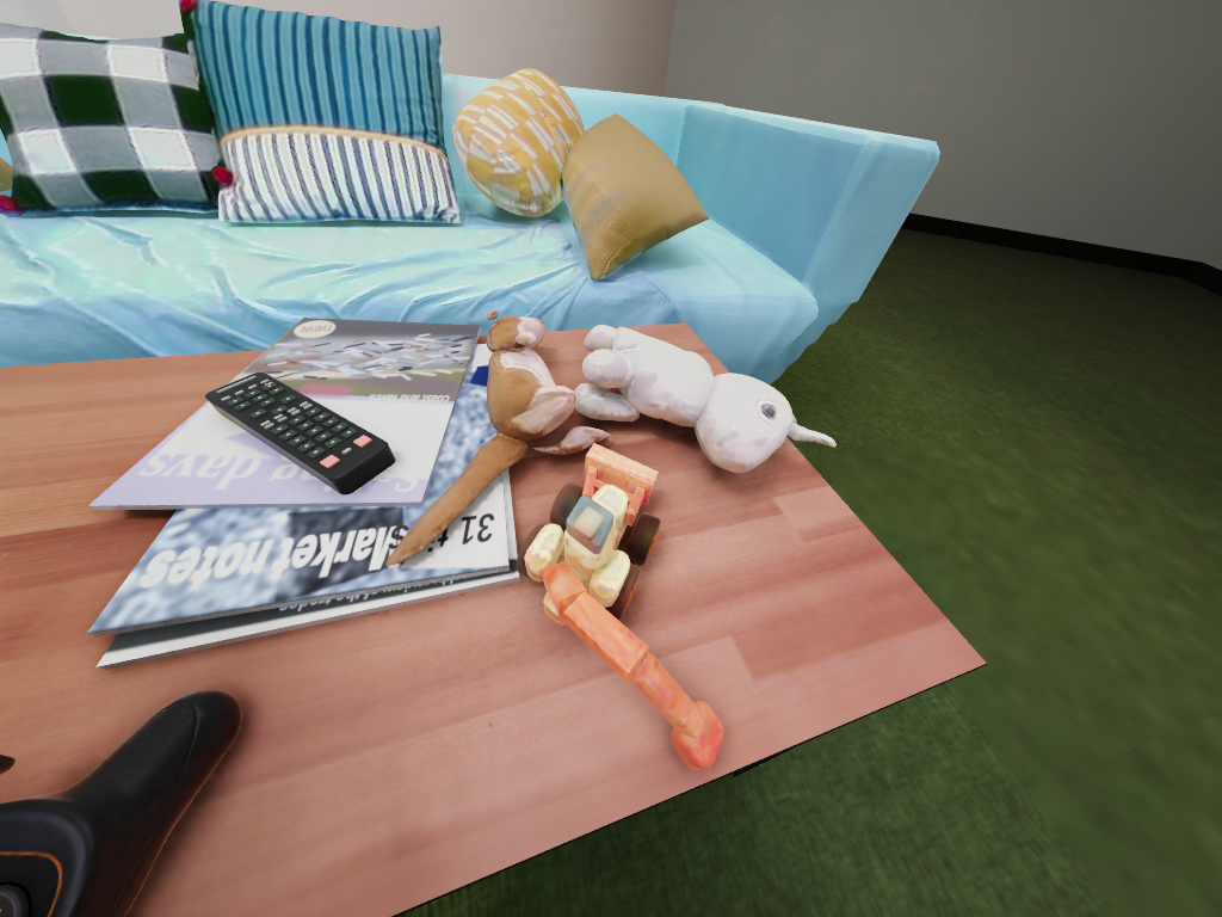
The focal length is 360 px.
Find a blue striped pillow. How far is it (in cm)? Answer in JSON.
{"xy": [357, 96], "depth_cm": 70.5}
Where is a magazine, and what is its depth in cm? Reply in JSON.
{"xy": [250, 628], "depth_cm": 19.4}
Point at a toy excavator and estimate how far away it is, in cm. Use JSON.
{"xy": [594, 577], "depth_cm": 19.2}
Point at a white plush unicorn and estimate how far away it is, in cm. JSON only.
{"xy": [672, 382], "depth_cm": 29.1}
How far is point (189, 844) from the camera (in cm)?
14.5
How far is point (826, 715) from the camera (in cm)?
19.3
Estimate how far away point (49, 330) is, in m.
0.448
